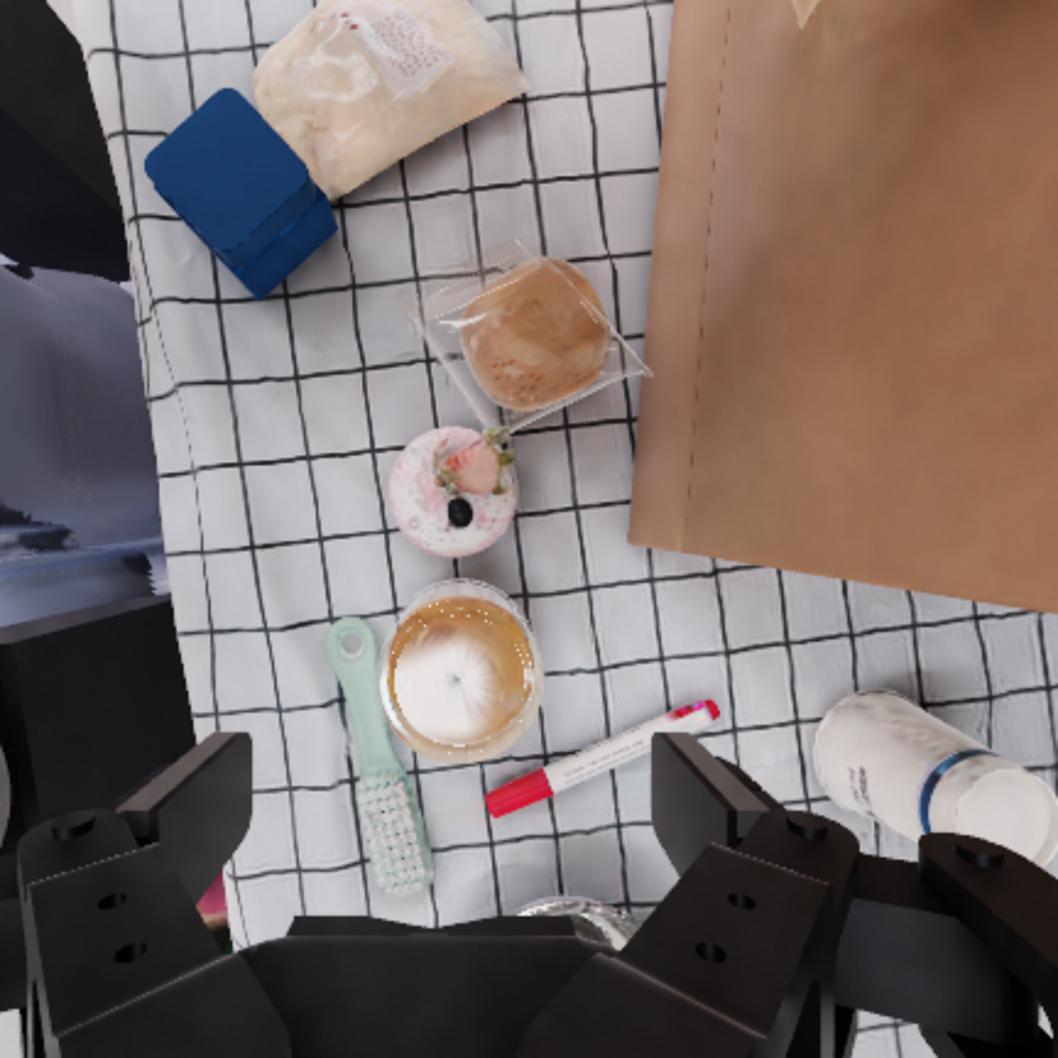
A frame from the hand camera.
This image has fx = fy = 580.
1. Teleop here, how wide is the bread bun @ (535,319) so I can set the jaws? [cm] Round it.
about 9 cm
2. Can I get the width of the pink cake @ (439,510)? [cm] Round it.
about 7 cm
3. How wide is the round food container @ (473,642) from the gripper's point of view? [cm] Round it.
about 8 cm
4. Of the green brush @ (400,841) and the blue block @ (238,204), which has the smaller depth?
the blue block
